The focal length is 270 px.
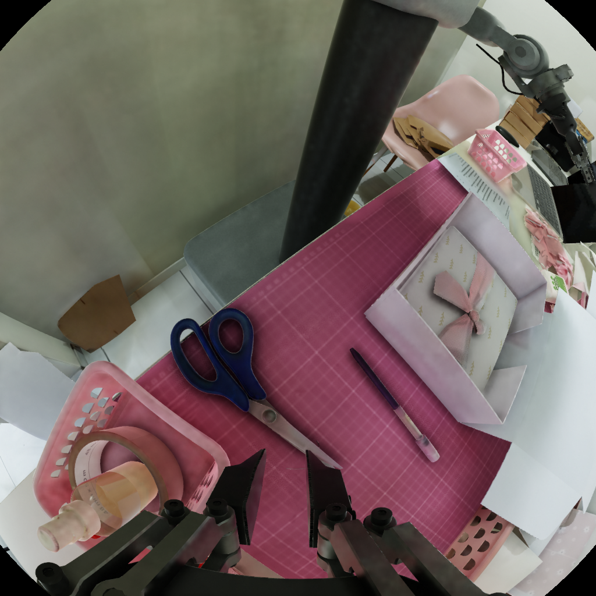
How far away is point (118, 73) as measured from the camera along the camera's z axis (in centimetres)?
29.3

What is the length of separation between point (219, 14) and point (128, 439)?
70.6 centimetres

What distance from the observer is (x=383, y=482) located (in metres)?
0.20

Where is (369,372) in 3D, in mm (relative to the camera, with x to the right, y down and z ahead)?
(67, 69, 235)

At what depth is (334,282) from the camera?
0.27 metres

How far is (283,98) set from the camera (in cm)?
65.6

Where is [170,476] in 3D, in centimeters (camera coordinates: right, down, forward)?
(-9.7, 13.6, 15.5)

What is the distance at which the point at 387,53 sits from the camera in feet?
0.72

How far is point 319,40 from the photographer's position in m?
0.51

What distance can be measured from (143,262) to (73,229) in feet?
1.10

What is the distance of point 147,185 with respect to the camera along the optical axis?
23.40 inches

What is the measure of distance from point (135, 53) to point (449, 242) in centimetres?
63.2

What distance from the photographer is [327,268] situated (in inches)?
10.89

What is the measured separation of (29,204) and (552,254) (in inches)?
44.10

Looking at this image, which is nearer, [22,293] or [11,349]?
[11,349]

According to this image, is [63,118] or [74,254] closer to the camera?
[63,118]

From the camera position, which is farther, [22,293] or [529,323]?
[22,293]
